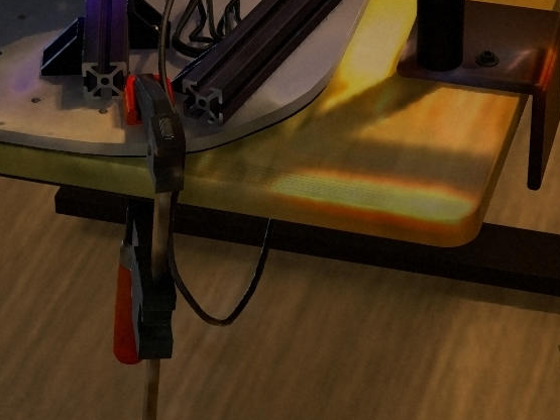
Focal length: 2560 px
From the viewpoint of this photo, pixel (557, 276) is 2.7 m away.
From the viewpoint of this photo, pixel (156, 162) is 1.4 m away.
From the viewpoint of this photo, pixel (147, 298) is 1.4 m away.
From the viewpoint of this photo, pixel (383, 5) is 1.6 m away.
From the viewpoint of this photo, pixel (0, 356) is 2.7 m away.
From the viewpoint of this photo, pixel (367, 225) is 1.4 m away.
